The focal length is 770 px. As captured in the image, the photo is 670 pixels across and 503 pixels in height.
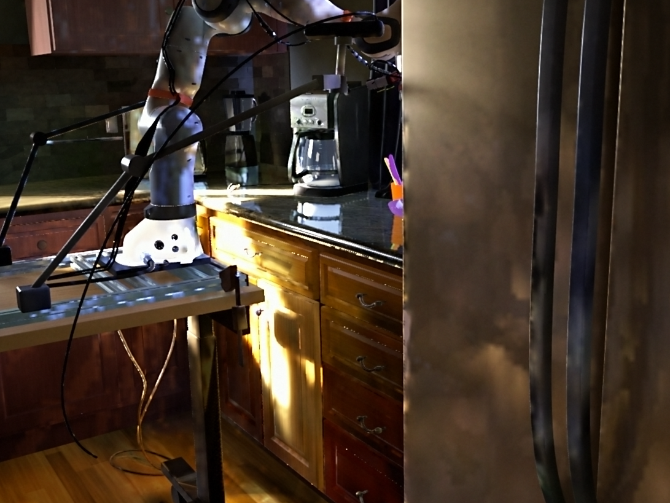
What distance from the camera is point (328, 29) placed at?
1635mm

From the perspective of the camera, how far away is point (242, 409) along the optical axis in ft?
8.51

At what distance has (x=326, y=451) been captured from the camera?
213.7 cm

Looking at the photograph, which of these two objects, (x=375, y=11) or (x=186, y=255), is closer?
(x=186, y=255)

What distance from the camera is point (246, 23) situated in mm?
1937

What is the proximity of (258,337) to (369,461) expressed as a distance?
0.61 m

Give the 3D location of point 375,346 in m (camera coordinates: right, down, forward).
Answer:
(0.099, 0.232, 1.870)

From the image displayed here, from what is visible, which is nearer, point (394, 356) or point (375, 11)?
point (394, 356)

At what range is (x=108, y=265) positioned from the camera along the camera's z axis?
190.4 cm

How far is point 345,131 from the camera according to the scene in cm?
250.6

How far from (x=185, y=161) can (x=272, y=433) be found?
0.96 metres

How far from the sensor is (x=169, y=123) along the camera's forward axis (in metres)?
1.83

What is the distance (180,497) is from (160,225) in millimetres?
927

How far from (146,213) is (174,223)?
0.08 m

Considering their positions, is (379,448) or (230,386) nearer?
(379,448)

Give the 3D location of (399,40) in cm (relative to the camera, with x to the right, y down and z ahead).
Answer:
(14.9, -48.8, 177.1)

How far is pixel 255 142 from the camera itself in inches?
135.45
